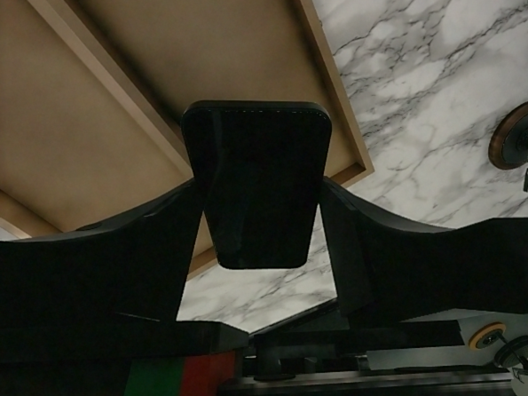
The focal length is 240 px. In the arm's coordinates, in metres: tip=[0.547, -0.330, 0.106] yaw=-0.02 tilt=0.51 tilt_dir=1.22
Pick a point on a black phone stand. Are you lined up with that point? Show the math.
Black phone stand: at (504, 152)
Spot straight below the gripper: (246, 128)
Error right in the image ≈ 0.323 m
Error up in the image ≈ -0.052 m
Image right, in the arm's axes = (cos(yaw), sin(yaw)) = (cos(-0.02), sin(-0.02)) = (1.000, -0.020)
Image up, in the arm's axes = (-sin(yaw), cos(yaw)) = (0.020, 1.000)
Move = error right · image right + error up · image up = 0.323 · (1.000, -0.020) + (-0.052) · (0.020, 1.000) = (0.322, -0.058) m
New position = tip + move = (0.547, -0.330) + (0.322, -0.058) = (0.869, -0.388) m
Distance to move = √(0.322² + (-0.058)²) = 0.327 m
Lined up (within 0.02 m)? 0.327 ≥ 0.02, so no
